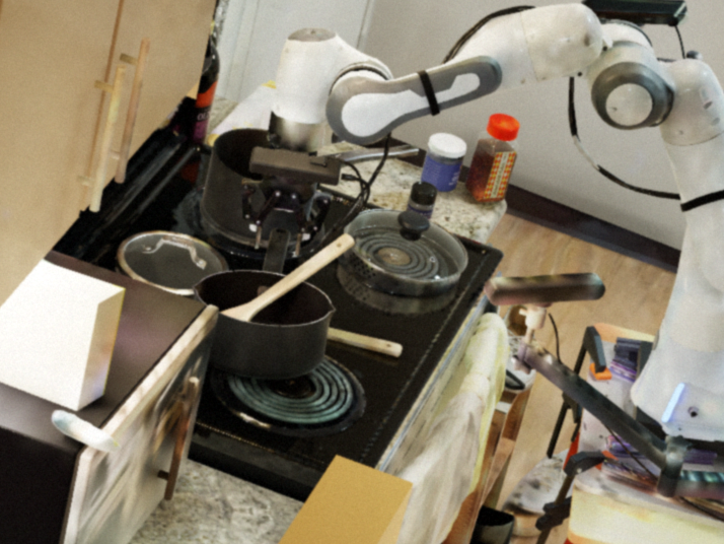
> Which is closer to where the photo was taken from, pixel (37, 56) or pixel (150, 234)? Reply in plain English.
Depth-wise, of pixel (37, 56) and pixel (150, 234), the nearer is pixel (37, 56).
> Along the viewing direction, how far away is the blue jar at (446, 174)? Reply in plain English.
The depth at the blue jar at (446, 174) is 4.96 metres.
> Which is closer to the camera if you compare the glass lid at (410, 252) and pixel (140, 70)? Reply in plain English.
Between the glass lid at (410, 252) and pixel (140, 70), the one more in the foreground is pixel (140, 70).
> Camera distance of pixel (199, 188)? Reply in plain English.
Pixel (199, 188) lies at roughly 4.71 metres from the camera.
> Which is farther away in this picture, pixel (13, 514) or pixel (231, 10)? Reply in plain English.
When pixel (13, 514) and pixel (231, 10) are compared by camera distance, the farther is pixel (231, 10).
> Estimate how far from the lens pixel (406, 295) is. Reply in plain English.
Relative to the camera, pixel (406, 295) sits at a depth of 4.57 metres.
